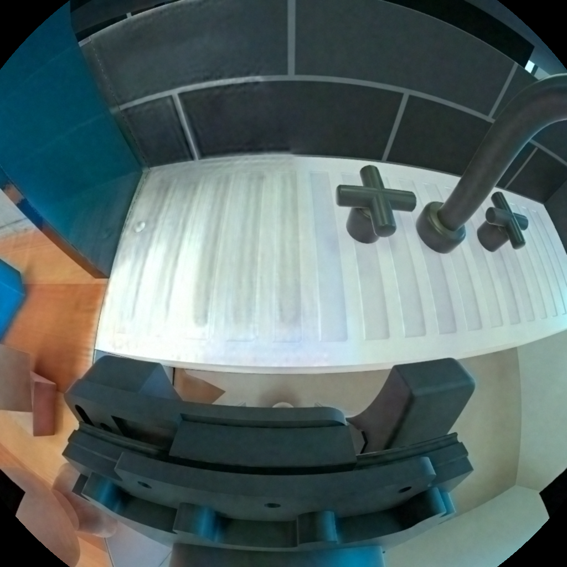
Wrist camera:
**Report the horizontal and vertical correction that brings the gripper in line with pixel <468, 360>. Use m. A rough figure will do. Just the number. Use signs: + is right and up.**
(+0.17, +0.00)

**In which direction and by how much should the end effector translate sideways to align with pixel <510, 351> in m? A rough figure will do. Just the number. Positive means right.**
+0.24

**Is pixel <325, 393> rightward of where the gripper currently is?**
yes

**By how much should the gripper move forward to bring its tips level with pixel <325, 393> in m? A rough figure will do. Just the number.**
0.02

